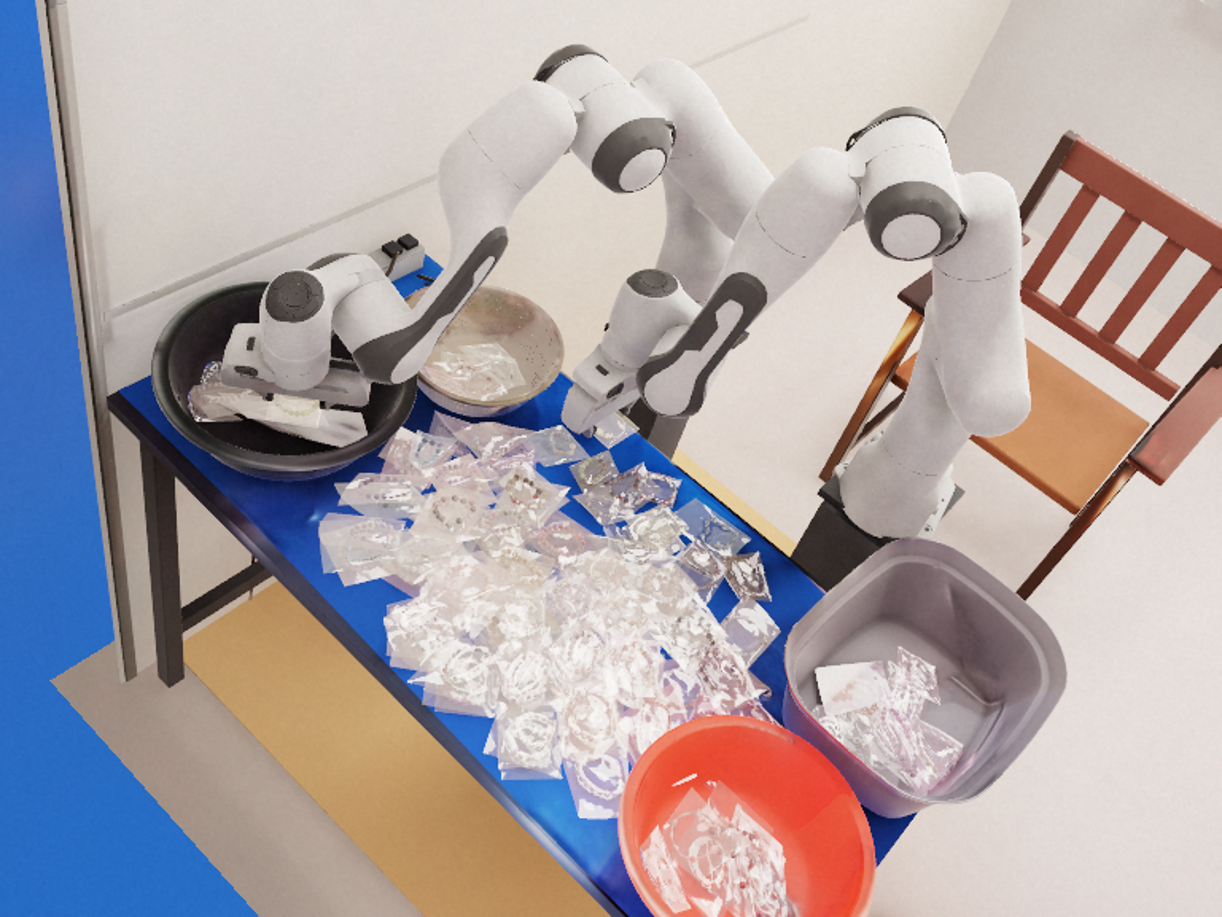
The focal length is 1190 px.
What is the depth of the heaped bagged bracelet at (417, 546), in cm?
158.1
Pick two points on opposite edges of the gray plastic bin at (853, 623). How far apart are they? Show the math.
Physical size ≈ 31.3 cm
Edges: (830, 589), (1008, 767)
Size in the image = √((1008 - 830)² + (767 - 589)²) = 252 px
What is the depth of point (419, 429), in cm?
179.1
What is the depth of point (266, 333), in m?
1.472
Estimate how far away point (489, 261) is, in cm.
149.0
